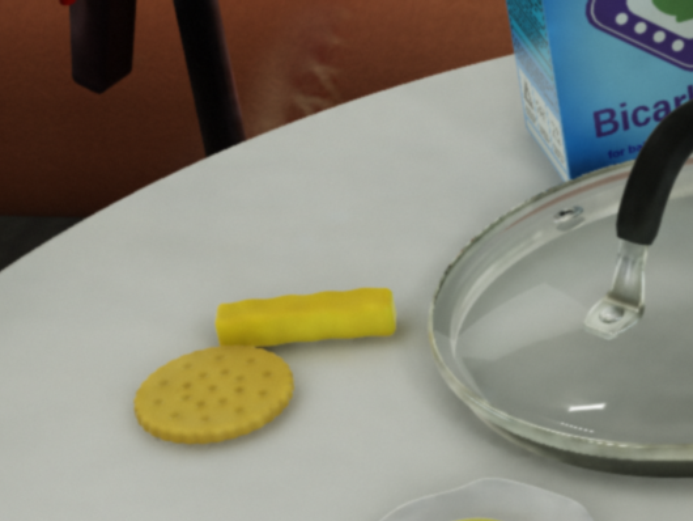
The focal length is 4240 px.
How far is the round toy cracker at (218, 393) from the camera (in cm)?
124.9
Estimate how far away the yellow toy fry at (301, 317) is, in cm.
126.5
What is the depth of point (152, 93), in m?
2.138
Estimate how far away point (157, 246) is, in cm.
132.7
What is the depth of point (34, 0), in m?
2.157
